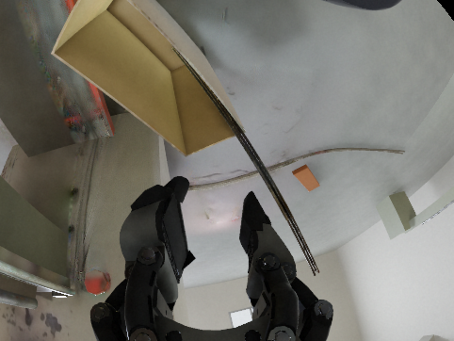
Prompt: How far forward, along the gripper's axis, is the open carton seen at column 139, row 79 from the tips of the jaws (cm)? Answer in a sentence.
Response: Looking down the gripper's axis, the fingertips are behind the open carton seen at column 139, row 79 by 38.7 cm.

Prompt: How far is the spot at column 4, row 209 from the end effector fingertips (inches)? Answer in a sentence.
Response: The distance separating the spot at column 4, row 209 from the fingertips is 14.7 in.

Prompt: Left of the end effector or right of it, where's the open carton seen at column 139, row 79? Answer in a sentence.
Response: The open carton seen at column 139, row 79 lies to the gripper's left.

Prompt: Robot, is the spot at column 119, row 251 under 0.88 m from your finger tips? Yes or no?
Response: yes

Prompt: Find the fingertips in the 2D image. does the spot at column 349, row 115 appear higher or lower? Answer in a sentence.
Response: The spot at column 349, row 115 is higher in the 2D image.

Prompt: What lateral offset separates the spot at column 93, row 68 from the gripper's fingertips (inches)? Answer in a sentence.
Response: Centering the tool tip on the spot at column 93, row 68 calls for a sideways translation of 7.6 in left.

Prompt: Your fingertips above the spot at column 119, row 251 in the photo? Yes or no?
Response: Yes.

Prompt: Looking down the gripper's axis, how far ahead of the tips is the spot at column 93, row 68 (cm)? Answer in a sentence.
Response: The forward distance from the fingertips along the gripper's axis to the spot at column 93, row 68 is 24.8 cm.

